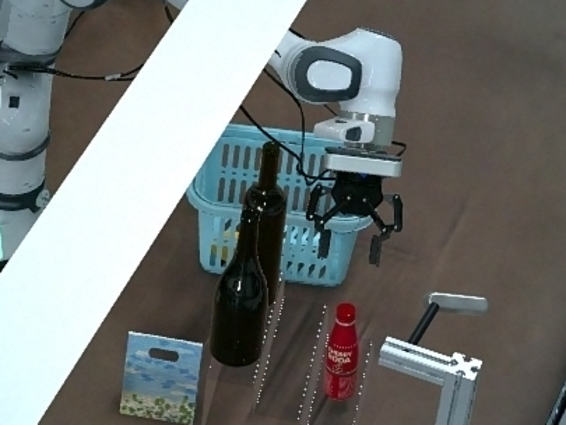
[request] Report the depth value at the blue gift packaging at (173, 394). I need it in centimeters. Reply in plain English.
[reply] Its depth is about 460 cm.
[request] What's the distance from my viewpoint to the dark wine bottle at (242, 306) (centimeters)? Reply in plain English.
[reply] Somewhere near 443 cm.
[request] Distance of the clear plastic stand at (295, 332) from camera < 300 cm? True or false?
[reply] False
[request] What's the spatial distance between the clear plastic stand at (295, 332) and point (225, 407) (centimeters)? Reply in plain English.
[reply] Estimated: 17 cm.
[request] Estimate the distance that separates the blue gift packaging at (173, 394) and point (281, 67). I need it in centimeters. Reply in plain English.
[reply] 56 cm or so.
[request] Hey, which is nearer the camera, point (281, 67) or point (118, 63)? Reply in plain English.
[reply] point (281, 67)
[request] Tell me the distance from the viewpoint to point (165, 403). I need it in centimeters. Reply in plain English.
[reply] Roughly 461 cm.
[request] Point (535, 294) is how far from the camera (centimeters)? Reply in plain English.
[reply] The depth is 495 cm.
